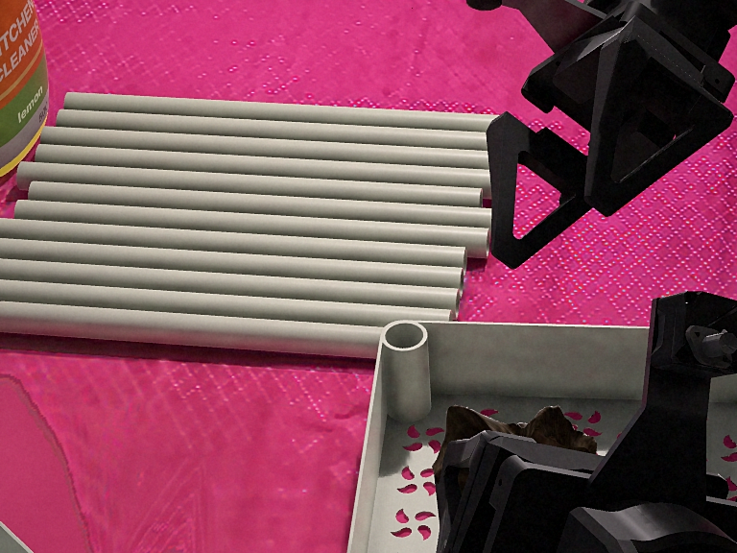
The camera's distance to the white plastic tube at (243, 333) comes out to one hundred thirty-two centimetres.
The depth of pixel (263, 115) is one hundred forty-eight centimetres.
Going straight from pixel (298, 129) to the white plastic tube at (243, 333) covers nineteen centimetres.
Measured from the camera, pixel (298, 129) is one hundred forty-six centimetres away.
